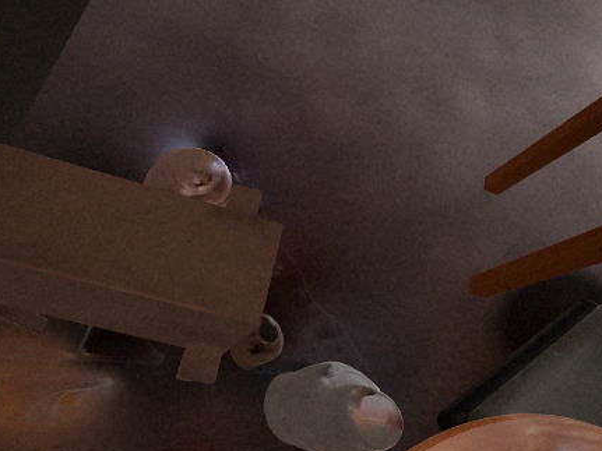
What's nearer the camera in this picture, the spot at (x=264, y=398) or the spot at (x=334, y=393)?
spot at (x=334, y=393)
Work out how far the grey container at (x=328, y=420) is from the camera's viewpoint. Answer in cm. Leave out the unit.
55.8
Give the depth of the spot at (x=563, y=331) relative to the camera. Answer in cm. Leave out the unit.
94.0
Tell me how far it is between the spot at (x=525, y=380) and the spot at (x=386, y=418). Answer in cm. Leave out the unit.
41.5
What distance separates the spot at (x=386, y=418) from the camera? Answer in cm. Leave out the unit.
52.7
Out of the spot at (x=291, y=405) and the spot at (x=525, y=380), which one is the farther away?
spot at (x=525, y=380)
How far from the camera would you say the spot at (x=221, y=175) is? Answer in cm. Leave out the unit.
82.5
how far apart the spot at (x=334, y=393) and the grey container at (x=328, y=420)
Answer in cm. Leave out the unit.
3.4
